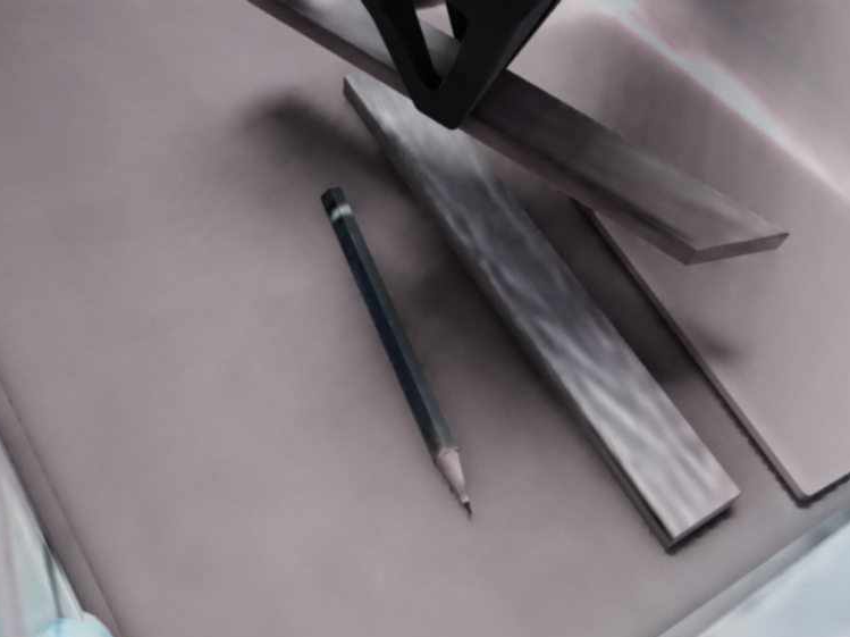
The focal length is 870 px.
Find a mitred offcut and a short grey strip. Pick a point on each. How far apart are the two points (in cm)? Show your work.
Mitred offcut: pixel (553, 150), depth ≈ 24.6 cm
Short grey strip: pixel (676, 459), depth ≈ 25.4 cm
Offset across the image ≈ 9.6 cm
Depth offset = 25.4 − 24.6 = 0.8 cm
Distance = √(offset across the image² + depth offset²) = √(9.6² + 0.8²) = 9.6 cm
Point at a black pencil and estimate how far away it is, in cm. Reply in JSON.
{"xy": [417, 387], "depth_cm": 25.6}
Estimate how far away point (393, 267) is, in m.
0.286
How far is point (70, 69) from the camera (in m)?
0.309
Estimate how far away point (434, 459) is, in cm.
24.9
